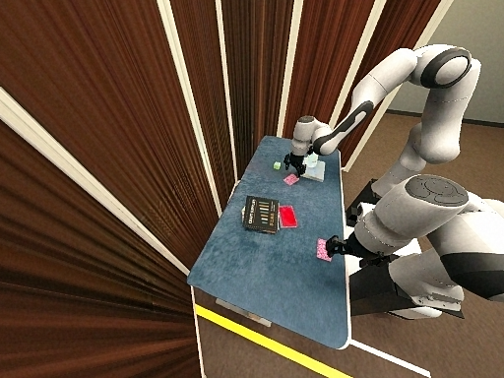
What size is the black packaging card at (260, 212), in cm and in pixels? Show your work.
True size ≈ 17.1 cm
Edges: (244, 210), (277, 215)
Apparent size = √((277 - 244)² + (215 - 210)²) = 33 px
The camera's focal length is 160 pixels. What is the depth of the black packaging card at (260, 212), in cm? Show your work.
Depth = focal length · true size / apparent size = 160 · 17.1 / 33 = 82.9 cm
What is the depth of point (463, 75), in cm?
48.0
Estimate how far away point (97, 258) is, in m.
0.431
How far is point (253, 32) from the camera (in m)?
1.036
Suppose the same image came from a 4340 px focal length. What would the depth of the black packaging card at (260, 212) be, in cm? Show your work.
Depth = focal length · true size / apparent size = 4340 · 17.1 / 33 = 2248.9 cm
